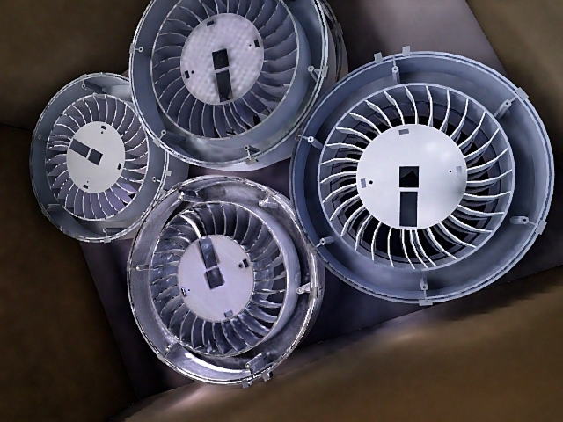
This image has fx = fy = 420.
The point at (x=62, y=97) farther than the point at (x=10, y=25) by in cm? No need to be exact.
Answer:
9
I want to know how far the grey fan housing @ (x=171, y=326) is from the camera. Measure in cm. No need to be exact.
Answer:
34
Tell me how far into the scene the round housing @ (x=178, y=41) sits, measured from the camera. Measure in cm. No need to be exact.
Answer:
34
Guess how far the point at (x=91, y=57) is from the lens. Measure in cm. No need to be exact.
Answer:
40
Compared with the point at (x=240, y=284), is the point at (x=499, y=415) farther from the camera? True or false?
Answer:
False.
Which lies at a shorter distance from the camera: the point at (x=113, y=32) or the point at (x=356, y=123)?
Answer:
point at (x=356, y=123)
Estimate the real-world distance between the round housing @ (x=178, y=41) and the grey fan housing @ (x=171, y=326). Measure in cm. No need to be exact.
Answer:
23
